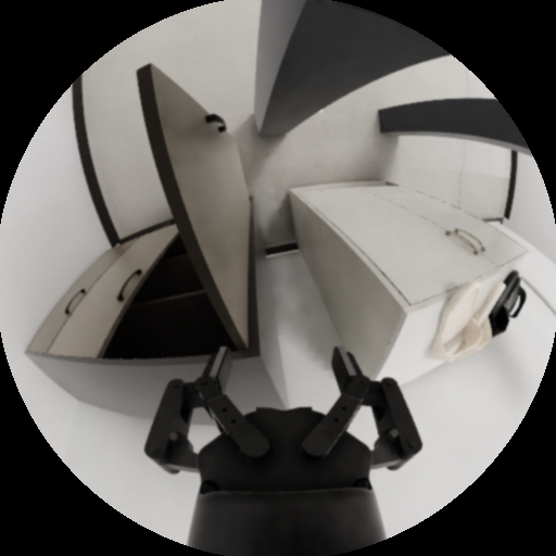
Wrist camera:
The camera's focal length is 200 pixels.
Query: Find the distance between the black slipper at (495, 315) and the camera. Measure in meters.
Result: about 0.287m
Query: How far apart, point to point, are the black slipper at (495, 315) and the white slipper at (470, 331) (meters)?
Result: about 0.222m
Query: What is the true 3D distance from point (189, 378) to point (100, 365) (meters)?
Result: about 0.173m
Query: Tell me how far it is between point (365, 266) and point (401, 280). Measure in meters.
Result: about 0.067m
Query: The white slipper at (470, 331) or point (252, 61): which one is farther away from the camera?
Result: point (252, 61)
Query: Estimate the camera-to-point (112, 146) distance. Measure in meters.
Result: about 0.602m
